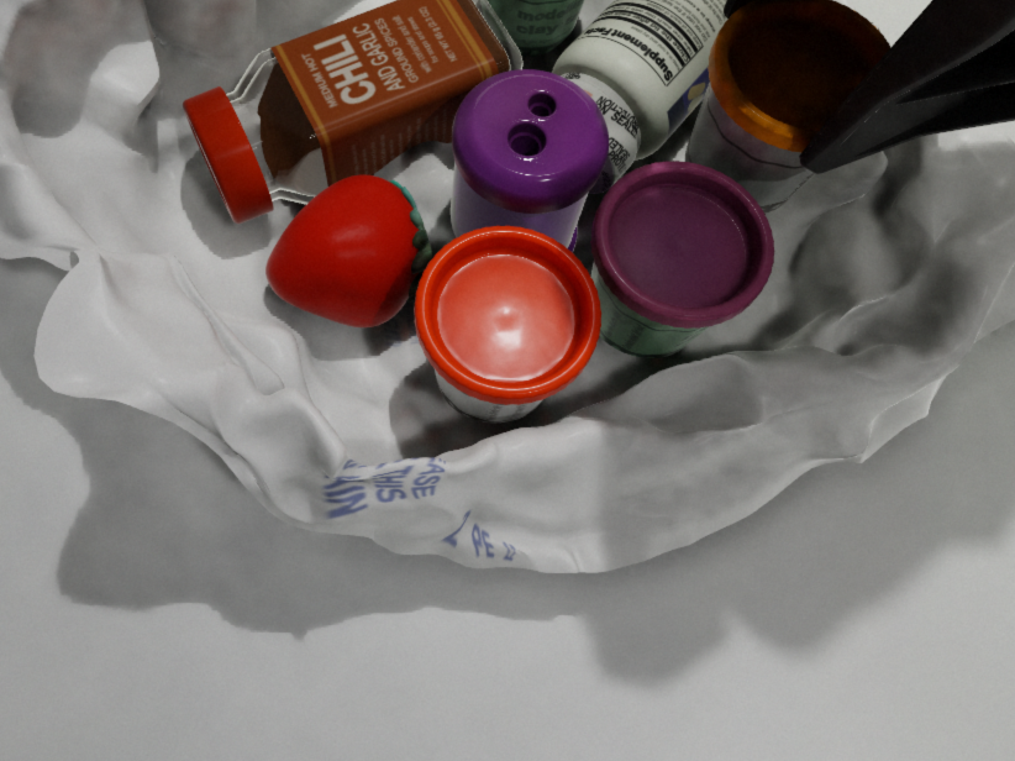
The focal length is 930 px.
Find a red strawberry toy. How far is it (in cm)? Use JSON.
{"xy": [346, 247], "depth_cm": 27.4}
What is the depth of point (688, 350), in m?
0.30
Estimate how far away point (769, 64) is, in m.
0.27
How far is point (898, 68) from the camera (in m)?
0.21
